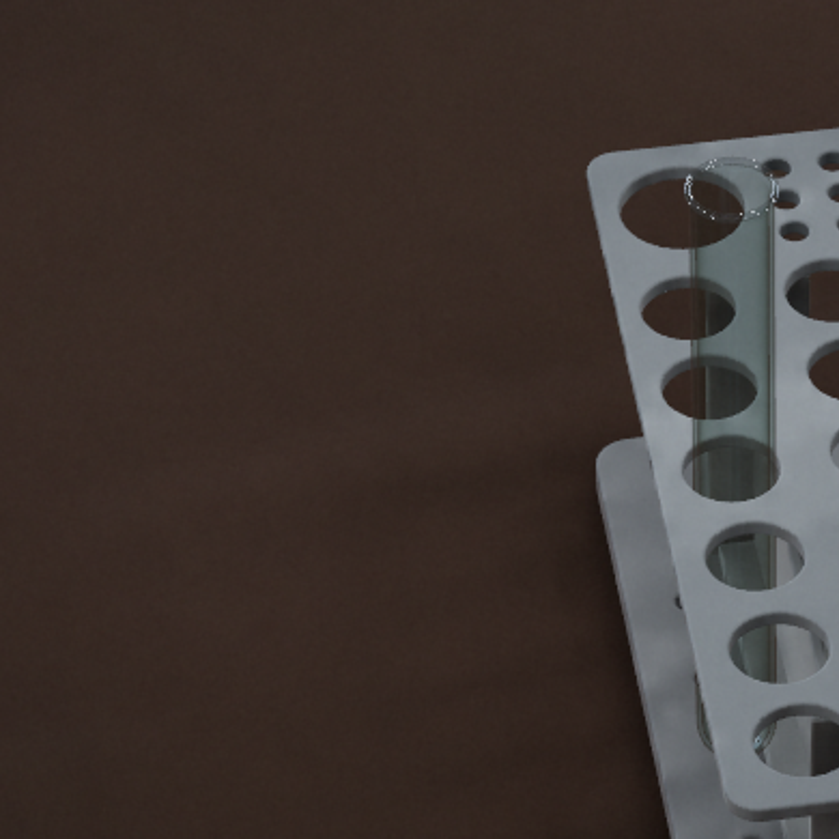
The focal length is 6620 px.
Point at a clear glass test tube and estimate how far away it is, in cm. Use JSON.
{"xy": [747, 411], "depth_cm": 144.2}
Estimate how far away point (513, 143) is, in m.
1.709
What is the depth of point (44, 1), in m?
1.758
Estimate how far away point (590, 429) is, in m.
1.625
